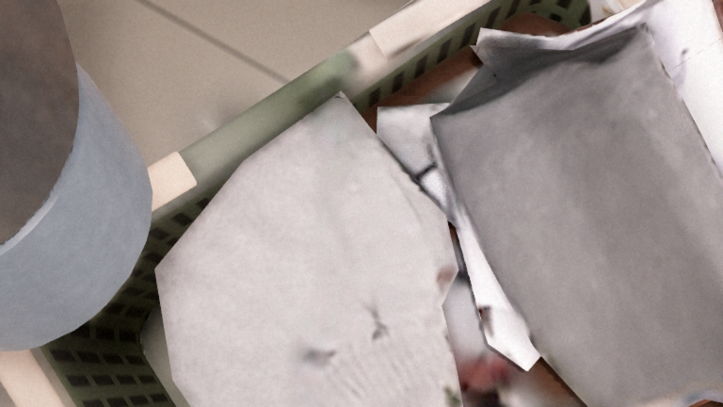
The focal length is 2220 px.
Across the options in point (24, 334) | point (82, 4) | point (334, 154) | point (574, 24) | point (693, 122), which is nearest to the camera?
point (24, 334)

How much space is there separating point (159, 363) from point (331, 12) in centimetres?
76.2

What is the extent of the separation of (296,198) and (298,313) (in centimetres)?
6.0

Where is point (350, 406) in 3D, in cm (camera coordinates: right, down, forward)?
(-0.5, 10.1, 110.1)

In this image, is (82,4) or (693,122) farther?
(82,4)

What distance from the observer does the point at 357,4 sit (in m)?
2.074

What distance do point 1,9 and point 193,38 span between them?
144.3 cm

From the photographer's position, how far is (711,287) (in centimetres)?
106.4

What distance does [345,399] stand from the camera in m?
1.101

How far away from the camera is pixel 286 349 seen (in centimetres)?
110.7

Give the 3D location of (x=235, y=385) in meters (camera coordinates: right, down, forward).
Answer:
(-0.062, 0.090, 1.102)

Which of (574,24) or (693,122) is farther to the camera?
(574,24)

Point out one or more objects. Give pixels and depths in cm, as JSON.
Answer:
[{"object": "light grey garment", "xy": [329, 225], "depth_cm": 112.5}]

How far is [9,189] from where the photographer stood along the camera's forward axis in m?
0.626

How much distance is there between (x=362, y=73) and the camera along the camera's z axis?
115.4cm

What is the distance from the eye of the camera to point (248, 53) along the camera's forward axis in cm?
206.5

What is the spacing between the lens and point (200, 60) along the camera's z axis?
206.2 cm

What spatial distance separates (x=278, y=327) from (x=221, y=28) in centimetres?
98.6
